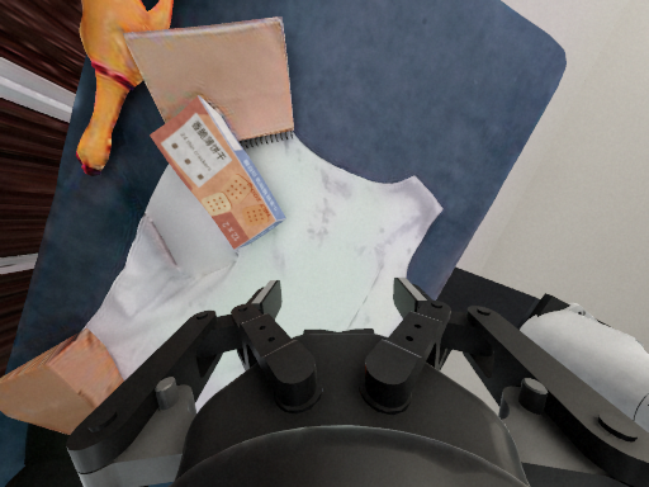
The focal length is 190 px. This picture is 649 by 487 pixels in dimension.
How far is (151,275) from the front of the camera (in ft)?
1.118

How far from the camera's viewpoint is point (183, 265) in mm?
340

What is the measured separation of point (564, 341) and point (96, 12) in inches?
32.67

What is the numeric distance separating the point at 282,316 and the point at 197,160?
0.288 meters

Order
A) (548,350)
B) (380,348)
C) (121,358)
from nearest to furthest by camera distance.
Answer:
(380,348), (548,350), (121,358)

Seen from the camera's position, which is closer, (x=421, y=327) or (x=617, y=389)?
(x=421, y=327)

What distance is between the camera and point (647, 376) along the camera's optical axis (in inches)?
9.97

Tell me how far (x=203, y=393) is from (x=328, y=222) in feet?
1.384

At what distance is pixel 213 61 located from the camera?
26.3 cm

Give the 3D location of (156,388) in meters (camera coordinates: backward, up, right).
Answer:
(-0.058, -0.045, -0.052)

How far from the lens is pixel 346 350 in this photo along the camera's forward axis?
0.071m

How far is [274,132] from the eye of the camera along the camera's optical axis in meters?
0.304

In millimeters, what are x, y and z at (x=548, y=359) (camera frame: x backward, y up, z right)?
(-62, -38, 73)

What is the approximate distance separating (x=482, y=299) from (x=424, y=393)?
571 mm

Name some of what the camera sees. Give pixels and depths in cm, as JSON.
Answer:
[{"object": "rubber chicken", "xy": [99, 41], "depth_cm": 23.9}, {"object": "brown spiral notebook", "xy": [169, 64], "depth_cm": 25.9}]

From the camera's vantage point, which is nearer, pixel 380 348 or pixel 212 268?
pixel 380 348

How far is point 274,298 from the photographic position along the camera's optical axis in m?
0.130

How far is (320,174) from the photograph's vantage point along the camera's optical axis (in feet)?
1.066
